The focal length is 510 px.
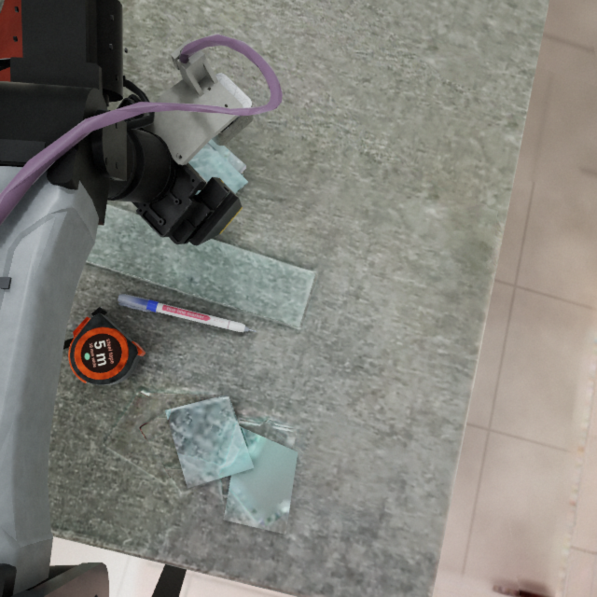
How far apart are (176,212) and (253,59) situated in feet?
0.52

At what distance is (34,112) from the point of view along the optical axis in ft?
0.81

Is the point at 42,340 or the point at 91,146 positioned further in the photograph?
the point at 91,146

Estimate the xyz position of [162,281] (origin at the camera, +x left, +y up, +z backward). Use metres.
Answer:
(0.146, 0.019, -0.549)

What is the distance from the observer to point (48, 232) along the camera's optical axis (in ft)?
0.76

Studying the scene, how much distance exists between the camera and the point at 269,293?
0.56 metres

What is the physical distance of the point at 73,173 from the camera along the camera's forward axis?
239mm

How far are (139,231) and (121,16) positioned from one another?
25.3 centimetres

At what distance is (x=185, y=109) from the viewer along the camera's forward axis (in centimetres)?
26.8

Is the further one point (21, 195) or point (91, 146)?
point (91, 146)

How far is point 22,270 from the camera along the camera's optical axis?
22.4 centimetres

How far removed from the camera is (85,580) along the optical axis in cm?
23.8

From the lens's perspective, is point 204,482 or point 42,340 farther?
point 204,482

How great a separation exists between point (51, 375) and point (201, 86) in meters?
0.27

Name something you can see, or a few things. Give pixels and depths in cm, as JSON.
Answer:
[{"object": "tape measure", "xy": [96, 344], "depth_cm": 50.1}]

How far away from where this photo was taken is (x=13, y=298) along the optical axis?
0.22 meters

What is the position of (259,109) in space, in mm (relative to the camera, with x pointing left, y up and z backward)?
(21, 100, -270)
